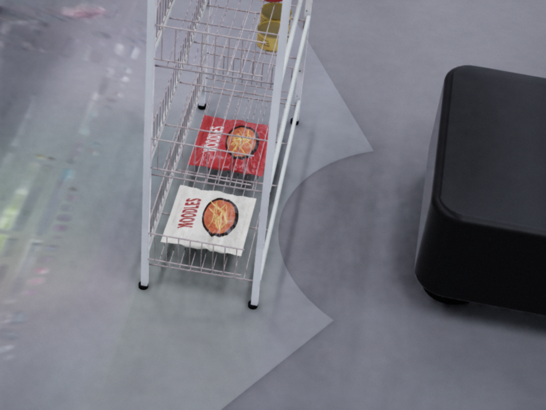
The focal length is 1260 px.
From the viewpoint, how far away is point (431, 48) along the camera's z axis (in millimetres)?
3607

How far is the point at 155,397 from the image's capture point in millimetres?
2544

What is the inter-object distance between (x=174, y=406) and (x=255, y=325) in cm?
28.5

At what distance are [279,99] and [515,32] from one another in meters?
1.530

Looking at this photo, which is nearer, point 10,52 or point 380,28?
point 10,52

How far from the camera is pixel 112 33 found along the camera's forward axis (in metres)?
3.521

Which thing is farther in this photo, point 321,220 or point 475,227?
point 321,220

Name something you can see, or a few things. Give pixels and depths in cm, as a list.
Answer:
- white wire rack (283, 53): 232.2 cm

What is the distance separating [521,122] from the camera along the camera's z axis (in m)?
2.844

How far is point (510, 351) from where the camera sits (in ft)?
8.960

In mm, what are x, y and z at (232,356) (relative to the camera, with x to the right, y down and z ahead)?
(-86, 317, 2647)

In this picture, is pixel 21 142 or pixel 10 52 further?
pixel 10 52

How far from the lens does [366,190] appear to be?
310.2 cm

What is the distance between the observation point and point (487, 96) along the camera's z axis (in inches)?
114.44

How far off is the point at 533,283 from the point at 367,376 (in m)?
0.401

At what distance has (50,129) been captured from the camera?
10.398 ft

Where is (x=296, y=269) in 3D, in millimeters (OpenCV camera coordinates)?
(53, 146, 2867)

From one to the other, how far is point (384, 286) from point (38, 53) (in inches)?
47.54
